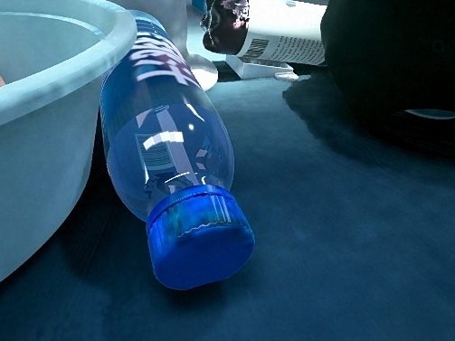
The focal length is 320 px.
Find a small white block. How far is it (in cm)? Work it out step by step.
Position in the image: (281, 71)
Edges: (230, 66), (294, 73)
Apparent size = sqrt((294 - 230)^2 + (73 - 66)^2) = 64 px
True size: about 7.2 cm
Distance from the camera = focal length * true size / apparent size = 320 * 7.2 / 64 = 36.0 cm
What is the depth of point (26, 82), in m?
0.09
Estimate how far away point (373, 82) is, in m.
0.23
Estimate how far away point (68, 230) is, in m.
0.17
